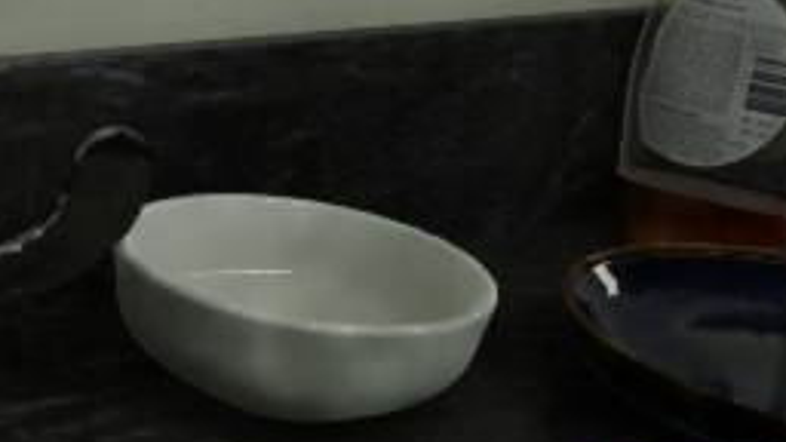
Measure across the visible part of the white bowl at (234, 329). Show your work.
Actual size: about 12.7 cm
Opposite edges: (117, 274), (478, 346)
Apparent size = sqrt((478 - 117)^2 + (346 - 274)^2) = 368 px
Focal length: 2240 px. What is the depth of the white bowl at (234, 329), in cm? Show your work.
Distance from the camera = focal length * actual size / apparent size = 2240 * 12.7 / 368 = 77.3 cm
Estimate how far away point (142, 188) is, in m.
0.720
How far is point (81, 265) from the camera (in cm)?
72.4
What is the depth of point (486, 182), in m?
1.009
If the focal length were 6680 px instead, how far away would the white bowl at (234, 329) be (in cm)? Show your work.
Distance from the camera = focal length * actual size / apparent size = 6680 * 12.7 / 368 = 230.5 cm
